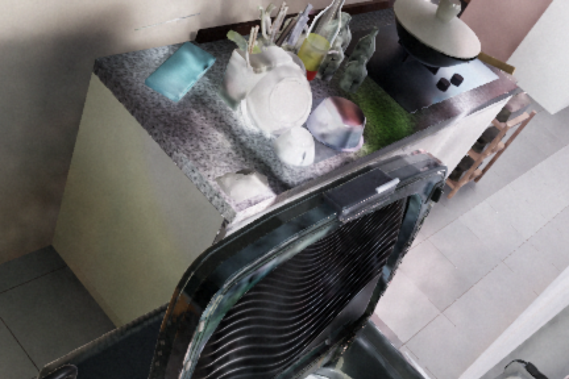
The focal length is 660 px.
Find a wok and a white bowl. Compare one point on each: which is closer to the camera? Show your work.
Wok: pixel (431, 57), depth ≈ 224.3 cm
White bowl: pixel (287, 149), depth ≈ 171.7 cm
Compare the depths: 171.7 < 224.3
Answer: white bowl
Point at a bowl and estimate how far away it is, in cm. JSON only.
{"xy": [340, 128], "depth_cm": 182.4}
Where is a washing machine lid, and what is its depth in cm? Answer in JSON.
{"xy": [202, 371], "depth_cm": 78.9}
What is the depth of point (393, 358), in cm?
125.5
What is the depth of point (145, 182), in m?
1.737
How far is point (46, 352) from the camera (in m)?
1.968
